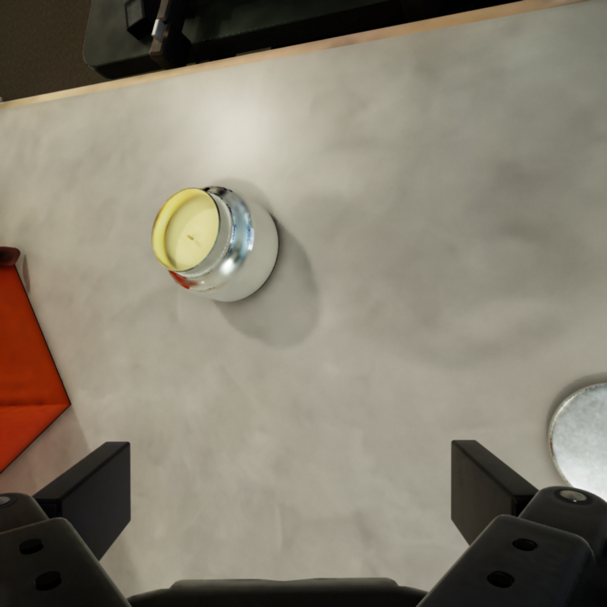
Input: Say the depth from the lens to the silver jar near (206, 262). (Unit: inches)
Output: 11.9 in.
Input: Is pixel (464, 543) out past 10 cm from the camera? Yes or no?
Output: yes
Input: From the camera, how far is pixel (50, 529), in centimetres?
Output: About 6.1 cm.
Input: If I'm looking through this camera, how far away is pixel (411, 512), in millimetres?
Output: 277 mm.
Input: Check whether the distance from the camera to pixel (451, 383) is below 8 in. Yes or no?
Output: no
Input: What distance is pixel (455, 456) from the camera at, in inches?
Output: 4.7 in from the camera.
